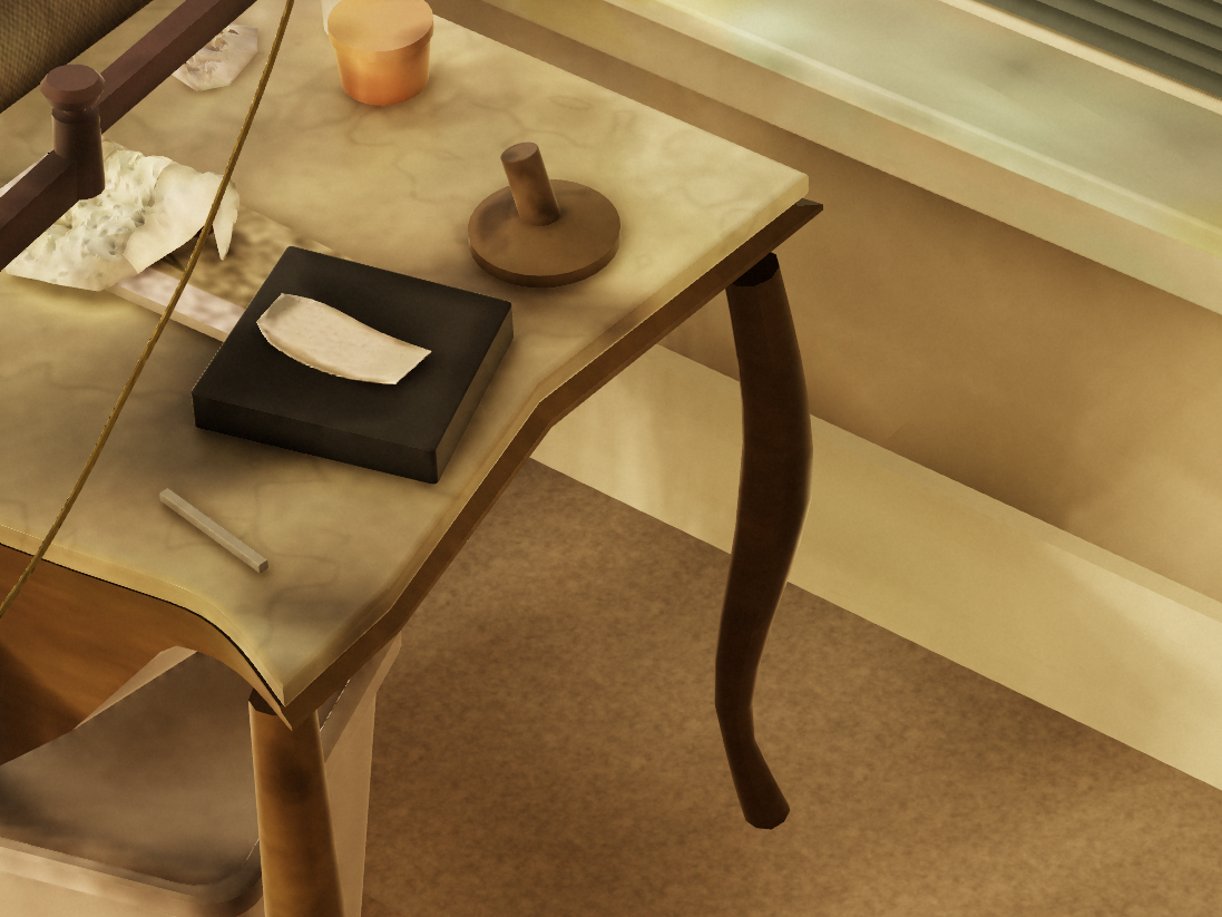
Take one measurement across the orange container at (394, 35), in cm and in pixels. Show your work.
Actual size ≈ 6.5 cm
Opposite edges: (334, 47), (429, 47)
Size in the image = 429 - 334 = 95 px
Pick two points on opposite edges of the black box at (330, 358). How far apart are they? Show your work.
Actual size ≈ 16.6 cm
Opposite edges: (230, 333), (482, 397)
Size in the image = √((482 - 230)² + (397 - 333)²) = 260 px
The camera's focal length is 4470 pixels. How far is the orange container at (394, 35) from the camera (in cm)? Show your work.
Distance from the camera = focal length · actual size / size in the image = 4470 · 6.5 / 95 = 305.8 cm
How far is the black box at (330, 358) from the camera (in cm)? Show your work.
Distance from the camera = focal length · actual size / size in the image = 4470 · 16.6 / 260 = 285.4 cm
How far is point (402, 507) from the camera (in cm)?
272.7
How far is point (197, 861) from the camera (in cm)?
288.1
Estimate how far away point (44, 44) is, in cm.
307.3
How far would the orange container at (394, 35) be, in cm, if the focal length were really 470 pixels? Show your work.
Distance from the camera = focal length · actual size / size in the image = 470 · 6.5 / 95 = 32.2 cm
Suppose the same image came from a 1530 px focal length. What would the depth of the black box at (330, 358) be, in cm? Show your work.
Distance from the camera = focal length · actual size / size in the image = 1530 · 16.6 / 260 = 97.7 cm
